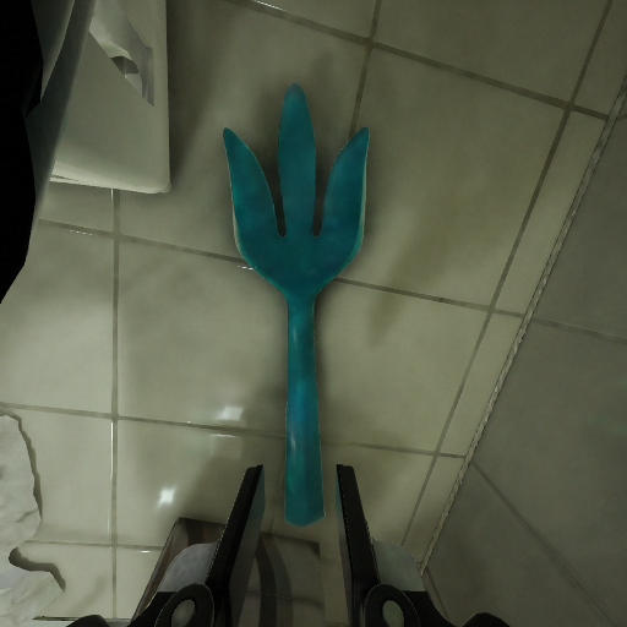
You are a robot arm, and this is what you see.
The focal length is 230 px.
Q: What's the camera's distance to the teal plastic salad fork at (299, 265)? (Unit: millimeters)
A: 120 millimeters
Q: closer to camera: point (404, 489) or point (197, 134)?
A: point (197, 134)
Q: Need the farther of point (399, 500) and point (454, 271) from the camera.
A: point (399, 500)
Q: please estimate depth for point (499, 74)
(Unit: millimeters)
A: 113 millimeters
